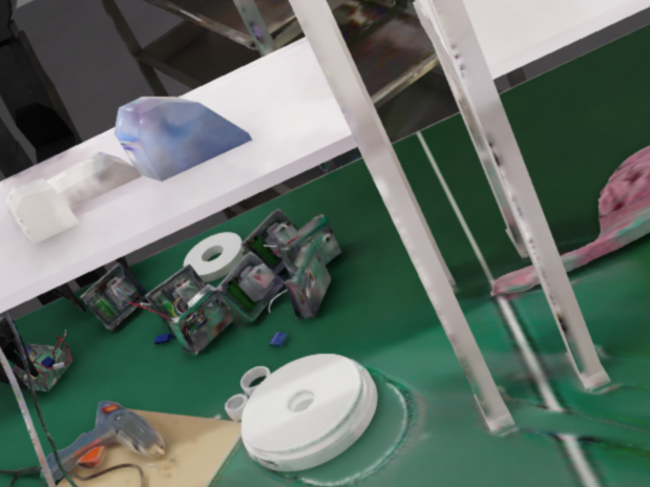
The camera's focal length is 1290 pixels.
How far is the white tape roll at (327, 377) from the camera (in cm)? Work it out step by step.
Actual size ~ 18.8 cm
Edges: (244, 436), (363, 377)
Apparent size = sqrt((363 - 244)**2 + (436 - 377)**2) = 133 px
Distance = focal length * actual size / apparent size = 1290 * 18.8 / 133 = 182.3 cm
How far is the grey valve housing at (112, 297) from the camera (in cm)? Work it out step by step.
Actual size ~ 9.6 cm
Edges: (94, 314), (135, 278)
Apparent size = sqrt((135 - 94)**2 + (314 - 278)**2) = 55 px
Distance = focal length * actual size / apparent size = 1290 * 9.6 / 55 = 225.2 cm
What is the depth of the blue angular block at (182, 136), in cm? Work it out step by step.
Actual size ~ 8.9 cm
Edges: (164, 96), (196, 165)
Apparent size = sqrt((196 - 164)**2 + (165 - 96)**2) = 76 px
Distance = focal length * actual size / apparent size = 1290 * 8.9 / 76 = 151.1 cm
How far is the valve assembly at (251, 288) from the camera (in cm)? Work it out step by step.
Actual size ~ 9.0 cm
Edges: (233, 310), (270, 268)
Apparent size = sqrt((270 - 233)**2 + (310 - 268)**2) = 56 px
Distance = focal length * actual size / apparent size = 1290 * 9.0 / 56 = 207.3 cm
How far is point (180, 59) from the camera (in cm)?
292.4
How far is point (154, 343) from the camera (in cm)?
213.4
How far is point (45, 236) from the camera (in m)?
1.546
